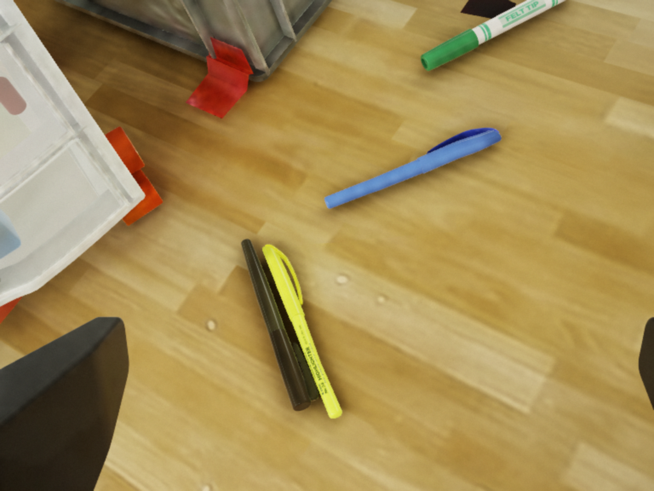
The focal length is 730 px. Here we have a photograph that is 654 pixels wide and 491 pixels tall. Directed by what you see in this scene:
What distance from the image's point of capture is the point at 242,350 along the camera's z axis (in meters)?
0.496

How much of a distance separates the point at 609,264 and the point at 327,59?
28.9 cm

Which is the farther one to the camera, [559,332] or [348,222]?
[348,222]

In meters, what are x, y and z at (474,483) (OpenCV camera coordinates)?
(0.086, 0.139, 0.425)

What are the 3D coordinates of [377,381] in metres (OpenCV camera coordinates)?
(0.033, 0.087, 0.468)

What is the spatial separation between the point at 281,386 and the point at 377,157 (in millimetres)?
192

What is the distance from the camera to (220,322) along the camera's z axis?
0.510 meters

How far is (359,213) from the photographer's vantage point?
1.755 ft

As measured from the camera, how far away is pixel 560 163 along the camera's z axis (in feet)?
1.724

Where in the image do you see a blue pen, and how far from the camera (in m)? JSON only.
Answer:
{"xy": [413, 167], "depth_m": 0.534}

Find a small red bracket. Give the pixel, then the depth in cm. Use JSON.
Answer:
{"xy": [220, 90], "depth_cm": 62.1}

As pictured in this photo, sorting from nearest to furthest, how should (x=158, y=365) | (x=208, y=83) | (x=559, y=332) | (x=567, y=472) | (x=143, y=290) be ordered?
(x=567, y=472) < (x=559, y=332) < (x=158, y=365) < (x=143, y=290) < (x=208, y=83)

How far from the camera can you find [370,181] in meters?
0.534

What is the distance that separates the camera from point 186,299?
52.4 centimetres

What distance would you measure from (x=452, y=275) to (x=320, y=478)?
6.29 inches

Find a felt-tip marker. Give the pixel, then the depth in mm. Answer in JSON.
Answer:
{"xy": [519, 12], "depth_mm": 588}

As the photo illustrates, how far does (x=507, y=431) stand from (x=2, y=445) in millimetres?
394

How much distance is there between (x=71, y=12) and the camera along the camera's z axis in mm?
714

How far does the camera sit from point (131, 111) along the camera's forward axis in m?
0.631

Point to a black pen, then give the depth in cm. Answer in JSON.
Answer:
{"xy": [301, 401], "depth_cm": 45.6}
